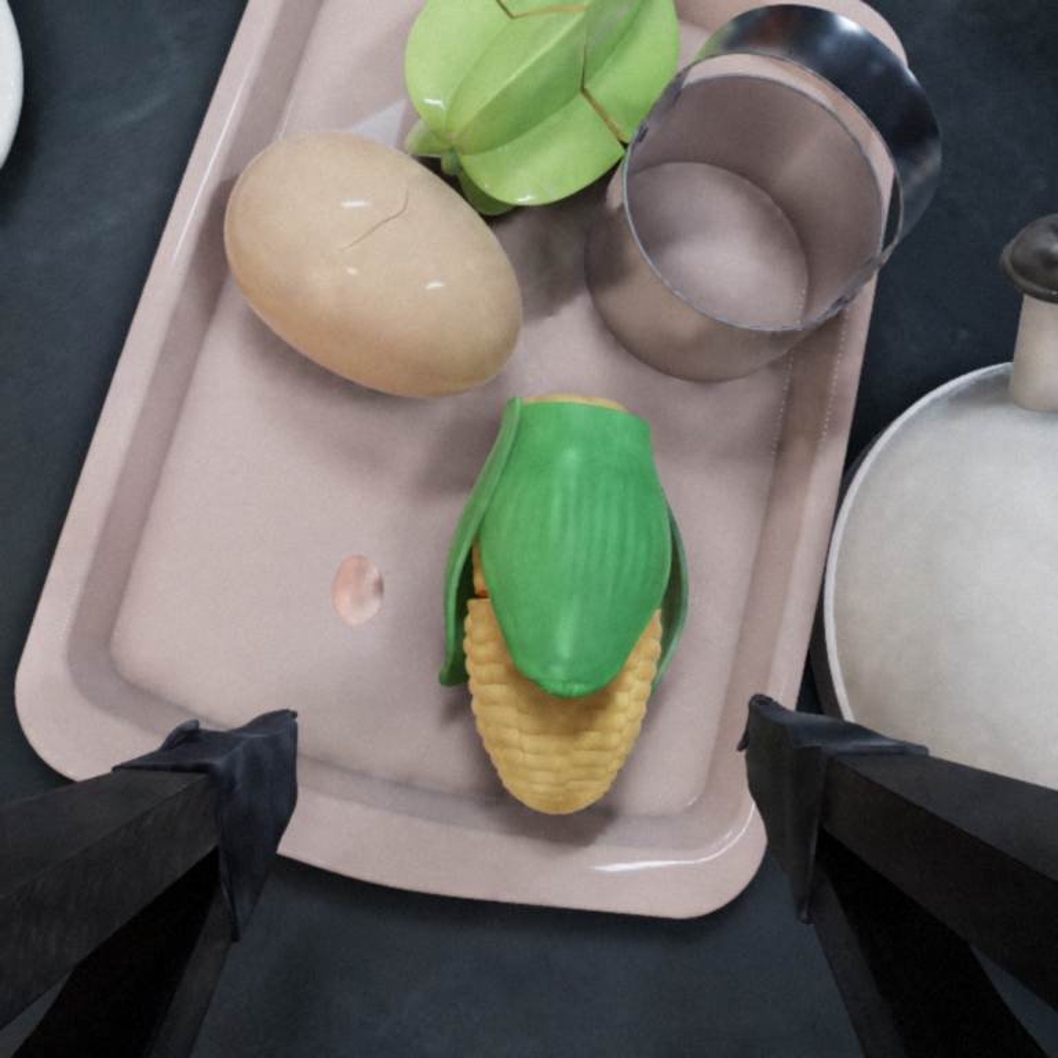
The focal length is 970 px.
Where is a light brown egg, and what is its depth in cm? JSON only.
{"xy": [404, 316], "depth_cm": 17.2}
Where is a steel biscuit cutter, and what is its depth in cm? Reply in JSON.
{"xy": [774, 112], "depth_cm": 20.8}
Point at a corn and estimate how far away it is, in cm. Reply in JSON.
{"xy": [586, 542], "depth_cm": 16.4}
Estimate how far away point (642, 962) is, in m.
0.20
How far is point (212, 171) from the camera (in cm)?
19.8
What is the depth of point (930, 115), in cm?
16.0
